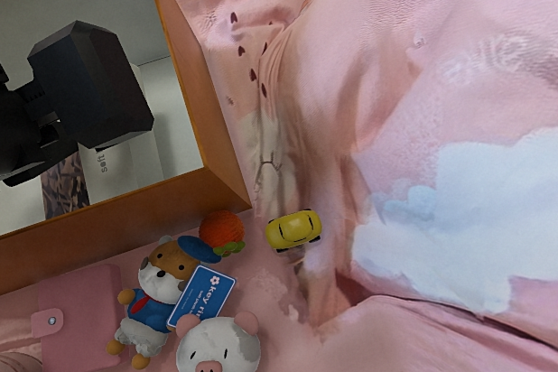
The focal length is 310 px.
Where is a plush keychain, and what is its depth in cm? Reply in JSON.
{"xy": [167, 287], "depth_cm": 25.9}
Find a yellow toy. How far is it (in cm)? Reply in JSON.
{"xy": [305, 221], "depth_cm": 28.6}
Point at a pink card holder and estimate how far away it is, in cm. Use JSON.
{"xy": [68, 320], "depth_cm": 27.8}
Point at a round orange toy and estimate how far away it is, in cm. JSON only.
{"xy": [227, 240], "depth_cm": 27.3}
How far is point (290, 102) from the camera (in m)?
0.294
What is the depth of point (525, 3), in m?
0.197
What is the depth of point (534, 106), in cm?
18.2
